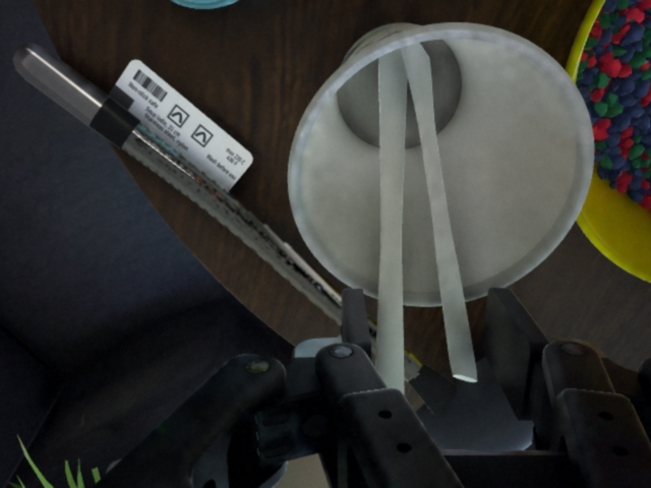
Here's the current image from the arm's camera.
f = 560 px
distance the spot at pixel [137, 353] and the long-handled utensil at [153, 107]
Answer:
Approximately 38.9in.
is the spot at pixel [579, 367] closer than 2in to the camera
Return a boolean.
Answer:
false
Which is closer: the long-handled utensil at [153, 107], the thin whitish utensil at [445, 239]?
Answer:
The thin whitish utensil is nearer the lens.
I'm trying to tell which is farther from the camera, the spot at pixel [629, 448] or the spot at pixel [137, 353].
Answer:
That's the spot at pixel [137, 353].
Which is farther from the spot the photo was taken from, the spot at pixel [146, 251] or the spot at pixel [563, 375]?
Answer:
Farther: the spot at pixel [146, 251]
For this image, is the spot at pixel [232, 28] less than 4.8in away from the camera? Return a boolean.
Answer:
false
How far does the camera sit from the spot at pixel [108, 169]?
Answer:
About 37.9in from the camera.
